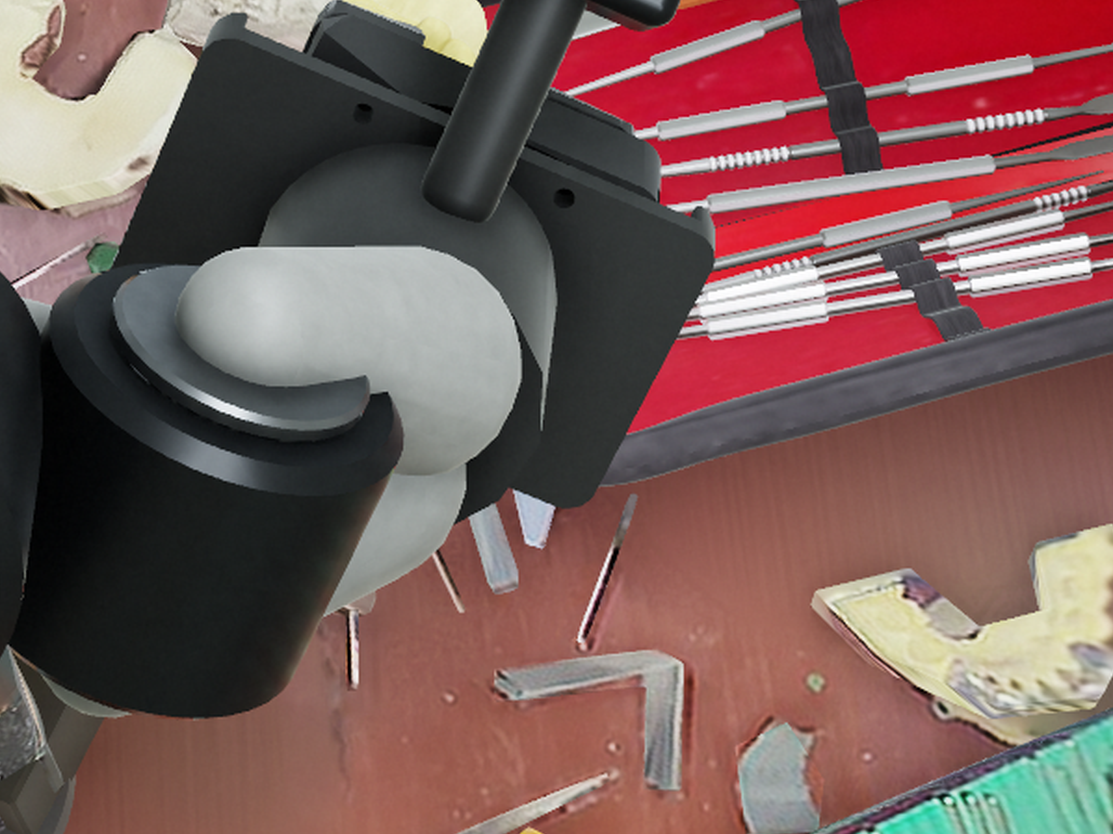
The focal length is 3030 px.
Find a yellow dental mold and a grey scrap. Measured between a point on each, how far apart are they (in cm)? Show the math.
Yellow dental mold: at (900, 636), depth ≈ 70.3 cm
Grey scrap: at (794, 799), depth ≈ 69.7 cm
Offset in the image plane ≈ 4.5 cm
Depth offset = 70.3 - 69.7 = 0.6 cm
Total distance = √(offset in the image plane² + depth offset²) = √(4.5² + 0.6²) = 4.5 cm
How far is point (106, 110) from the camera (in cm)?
75.3
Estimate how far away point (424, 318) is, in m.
0.484
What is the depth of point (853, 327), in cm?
71.5
